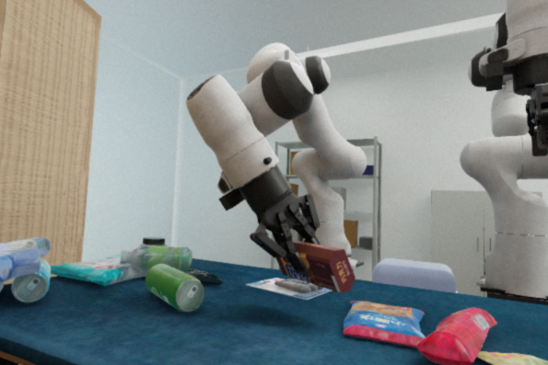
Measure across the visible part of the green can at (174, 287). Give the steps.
Actual size ≈ 5.4 cm
Endpoints: (167, 302), (182, 272)
Apparent size = sqrt((182 - 167)^2 + (302 - 272)^2) = 34 px
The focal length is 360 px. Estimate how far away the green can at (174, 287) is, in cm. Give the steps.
Depth = focal length * actual size / apparent size = 360 * 5.4 / 34 = 57.2 cm
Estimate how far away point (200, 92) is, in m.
0.552
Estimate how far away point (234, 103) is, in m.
0.555
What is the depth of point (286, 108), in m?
0.581
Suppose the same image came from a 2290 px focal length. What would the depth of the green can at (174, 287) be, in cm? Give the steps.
Depth = focal length * actual size / apparent size = 2290 * 5.4 / 34 = 363.7 cm
